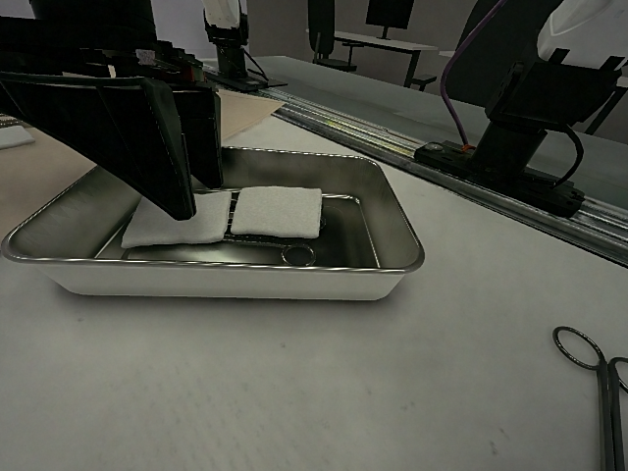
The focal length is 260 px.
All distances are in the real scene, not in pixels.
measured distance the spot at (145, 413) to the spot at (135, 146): 5.4 inches.
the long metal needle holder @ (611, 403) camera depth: 5.6 inches.
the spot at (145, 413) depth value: 4.8 inches.
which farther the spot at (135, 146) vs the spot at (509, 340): The spot at (509, 340).
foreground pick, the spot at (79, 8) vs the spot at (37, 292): The spot at (79, 8).
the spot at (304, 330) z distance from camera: 6.4 inches.
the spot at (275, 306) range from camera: 6.8 inches.
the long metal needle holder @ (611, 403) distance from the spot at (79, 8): 13.8 inches.
